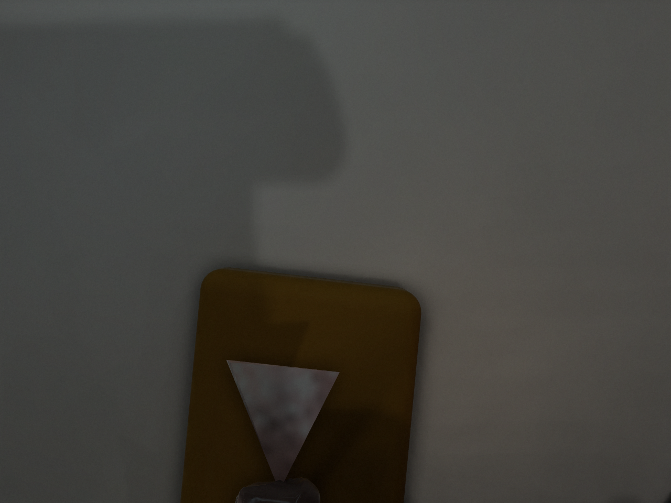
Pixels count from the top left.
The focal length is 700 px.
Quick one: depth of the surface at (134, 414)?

13.6 centimetres

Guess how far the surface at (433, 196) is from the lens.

13.5 centimetres

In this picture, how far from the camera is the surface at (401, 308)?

12.3 centimetres

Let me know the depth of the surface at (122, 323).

13.6 centimetres

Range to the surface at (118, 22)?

13.5 centimetres

